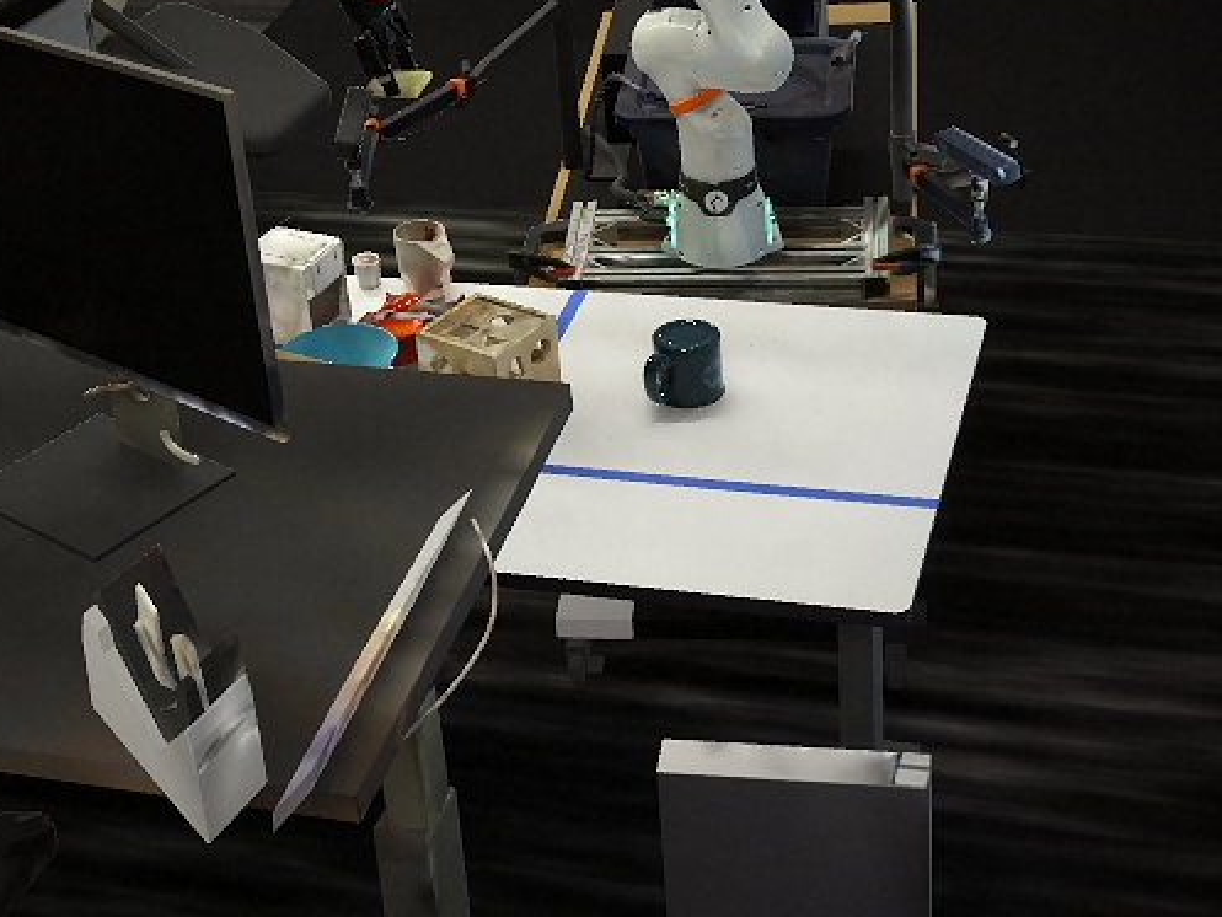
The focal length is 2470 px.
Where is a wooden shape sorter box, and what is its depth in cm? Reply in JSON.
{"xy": [453, 352], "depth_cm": 341.1}
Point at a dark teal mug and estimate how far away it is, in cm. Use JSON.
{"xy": [699, 350], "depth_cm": 343.0}
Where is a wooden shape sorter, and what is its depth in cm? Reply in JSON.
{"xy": [480, 315], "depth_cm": 348.1}
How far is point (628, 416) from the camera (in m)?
3.468
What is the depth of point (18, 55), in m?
2.369
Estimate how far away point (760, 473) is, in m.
3.306
